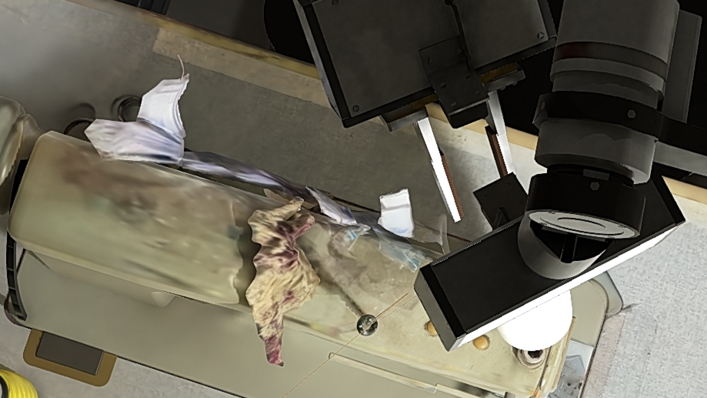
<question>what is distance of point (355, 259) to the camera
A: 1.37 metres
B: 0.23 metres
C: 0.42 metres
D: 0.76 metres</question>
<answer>A</answer>
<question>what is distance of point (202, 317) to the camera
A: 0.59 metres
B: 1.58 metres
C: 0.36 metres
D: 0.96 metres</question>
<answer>B</answer>
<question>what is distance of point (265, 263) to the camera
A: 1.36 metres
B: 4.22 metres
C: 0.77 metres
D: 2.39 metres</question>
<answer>A</answer>
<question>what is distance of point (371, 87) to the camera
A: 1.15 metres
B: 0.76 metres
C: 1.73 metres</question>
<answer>A</answer>
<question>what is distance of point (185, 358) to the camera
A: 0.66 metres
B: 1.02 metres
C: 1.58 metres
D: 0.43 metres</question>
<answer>C</answer>
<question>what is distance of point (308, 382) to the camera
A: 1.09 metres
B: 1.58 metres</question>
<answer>B</answer>
